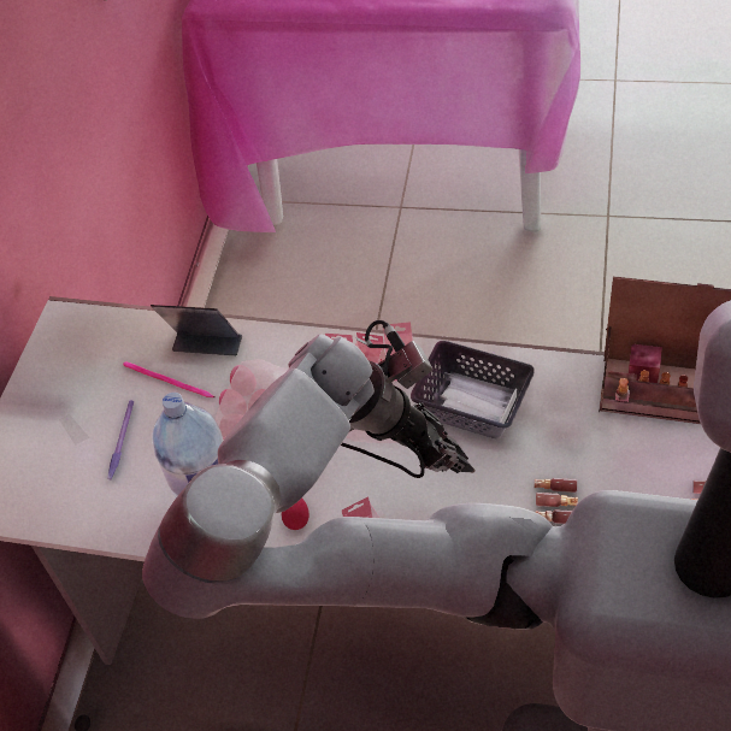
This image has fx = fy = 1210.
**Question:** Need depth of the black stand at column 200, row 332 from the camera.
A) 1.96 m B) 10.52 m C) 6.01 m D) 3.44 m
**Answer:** A) 1.96 m

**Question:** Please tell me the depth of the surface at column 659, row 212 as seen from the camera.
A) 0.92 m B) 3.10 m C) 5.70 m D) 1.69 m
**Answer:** B) 3.10 m

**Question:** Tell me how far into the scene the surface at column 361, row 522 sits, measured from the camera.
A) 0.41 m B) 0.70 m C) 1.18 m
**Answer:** C) 1.18 m

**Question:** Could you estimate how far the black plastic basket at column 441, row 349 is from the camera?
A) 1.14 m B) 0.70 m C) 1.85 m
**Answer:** C) 1.85 m

